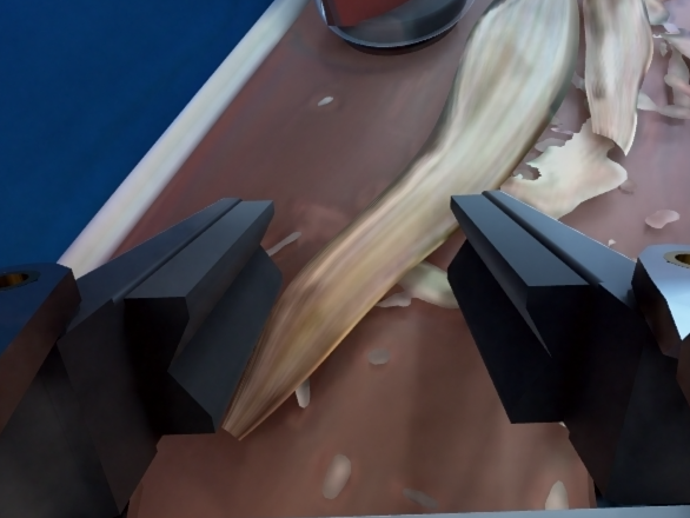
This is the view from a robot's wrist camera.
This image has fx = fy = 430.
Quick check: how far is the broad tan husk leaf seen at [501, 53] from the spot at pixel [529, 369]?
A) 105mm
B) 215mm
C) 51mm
A)
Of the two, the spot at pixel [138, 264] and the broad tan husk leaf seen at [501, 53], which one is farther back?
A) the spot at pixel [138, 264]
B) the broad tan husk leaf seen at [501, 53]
B)
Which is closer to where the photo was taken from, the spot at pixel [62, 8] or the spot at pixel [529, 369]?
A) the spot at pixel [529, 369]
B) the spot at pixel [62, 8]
A)
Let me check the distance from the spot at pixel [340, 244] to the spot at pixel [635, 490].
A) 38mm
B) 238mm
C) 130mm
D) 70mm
D)
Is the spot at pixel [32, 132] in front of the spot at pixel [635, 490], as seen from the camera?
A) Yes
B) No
B)
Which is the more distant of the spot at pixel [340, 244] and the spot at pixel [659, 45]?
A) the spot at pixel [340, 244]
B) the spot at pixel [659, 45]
B)
